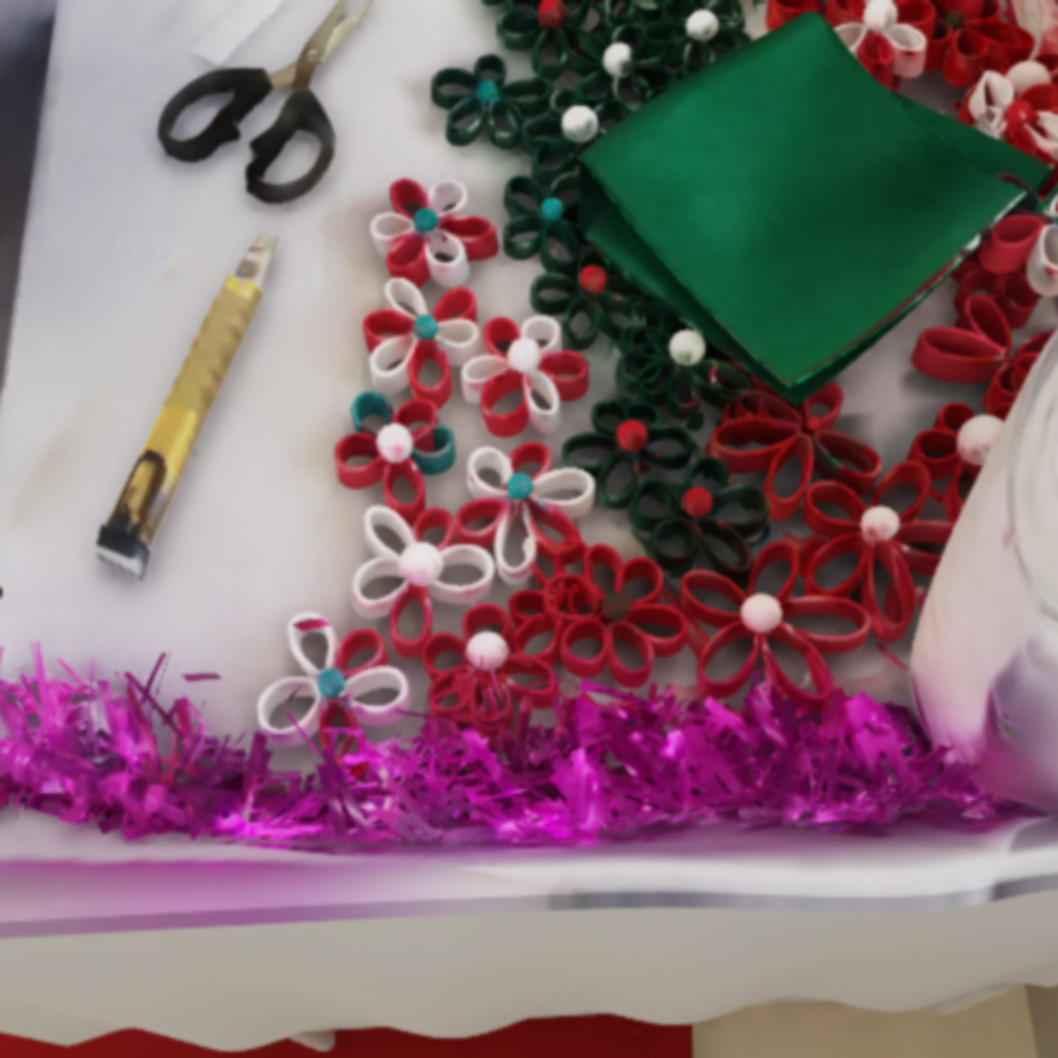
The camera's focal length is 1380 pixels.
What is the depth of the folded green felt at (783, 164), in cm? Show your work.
Actual span ≈ 12.6 cm
Opposite edges: (696, 71), (916, 306)
Apparent span = √((916 − 696)² + (306 − 71)²) = 322 px
Depth = focal length × actual span / apparent span = 1380 × 12.6 / 322 = 54.0 cm
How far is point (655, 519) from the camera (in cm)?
49.0
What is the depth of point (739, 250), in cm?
50.5
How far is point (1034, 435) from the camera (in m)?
0.385
